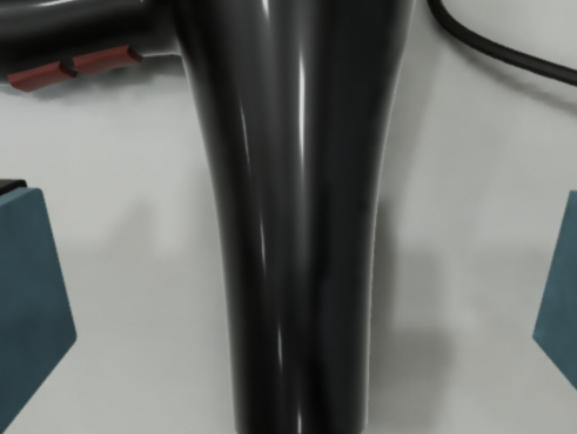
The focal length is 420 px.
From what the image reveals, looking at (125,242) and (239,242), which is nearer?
(239,242)

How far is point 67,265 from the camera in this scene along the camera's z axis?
0.171 m

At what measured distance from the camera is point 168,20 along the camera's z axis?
5.45 inches

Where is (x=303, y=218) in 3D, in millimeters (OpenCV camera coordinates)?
(4, 0, 115)

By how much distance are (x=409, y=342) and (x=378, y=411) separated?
0.028 metres

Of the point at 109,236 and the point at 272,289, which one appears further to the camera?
the point at 109,236

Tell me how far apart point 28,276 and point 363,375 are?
0.315ft

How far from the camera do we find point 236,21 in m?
0.112

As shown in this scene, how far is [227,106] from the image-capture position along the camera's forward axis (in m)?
0.118

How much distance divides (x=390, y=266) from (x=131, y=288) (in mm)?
104

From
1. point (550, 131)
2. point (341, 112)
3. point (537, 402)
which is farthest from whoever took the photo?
point (550, 131)

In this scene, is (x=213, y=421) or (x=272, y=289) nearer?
(x=272, y=289)

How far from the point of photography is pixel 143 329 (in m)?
0.166

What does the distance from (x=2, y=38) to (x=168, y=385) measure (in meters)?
0.136

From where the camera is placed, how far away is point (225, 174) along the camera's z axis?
123mm

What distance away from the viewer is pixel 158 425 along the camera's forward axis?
0.521 feet

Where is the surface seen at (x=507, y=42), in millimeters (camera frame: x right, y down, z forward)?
(95, -75, 185)

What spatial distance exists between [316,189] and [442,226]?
7.9cm

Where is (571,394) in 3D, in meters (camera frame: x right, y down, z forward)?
(0.110, 0.069, 0.157)

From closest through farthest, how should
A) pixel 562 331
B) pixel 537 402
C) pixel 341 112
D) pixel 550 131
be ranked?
pixel 562 331 → pixel 341 112 → pixel 537 402 → pixel 550 131

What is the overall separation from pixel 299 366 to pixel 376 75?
0.274 ft

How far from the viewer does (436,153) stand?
0.176m

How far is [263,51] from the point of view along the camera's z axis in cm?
11.1
